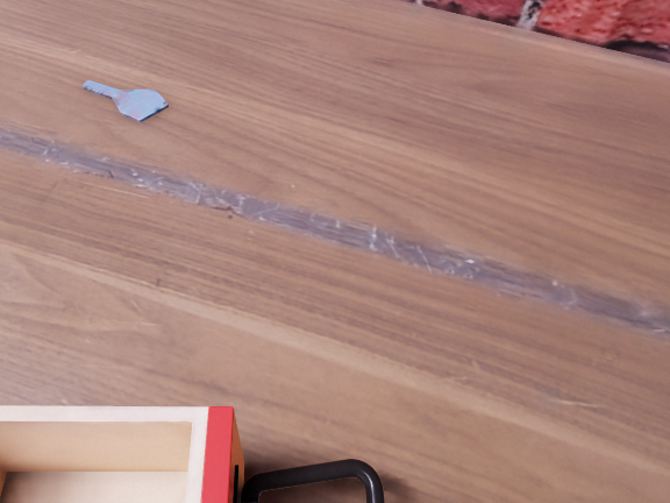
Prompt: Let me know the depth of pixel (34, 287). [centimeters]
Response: Around 32.6 centimeters.

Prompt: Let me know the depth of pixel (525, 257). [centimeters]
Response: Around 36.9 centimeters.

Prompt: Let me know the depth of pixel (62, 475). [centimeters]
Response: Around 27.0 centimeters.

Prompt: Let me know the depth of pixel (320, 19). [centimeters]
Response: Around 48.8 centimeters.

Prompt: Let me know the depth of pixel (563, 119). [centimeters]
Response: Around 44.3 centimeters.

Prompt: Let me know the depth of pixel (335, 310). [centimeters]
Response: Around 33.6 centimeters.

